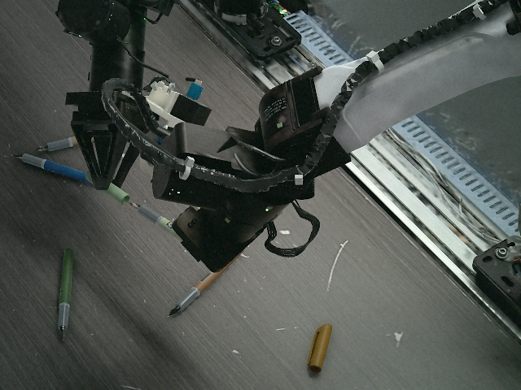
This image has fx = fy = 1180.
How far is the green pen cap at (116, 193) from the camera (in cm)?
134.1
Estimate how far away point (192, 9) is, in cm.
165.7
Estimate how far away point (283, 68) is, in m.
1.579
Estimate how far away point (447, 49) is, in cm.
97.3
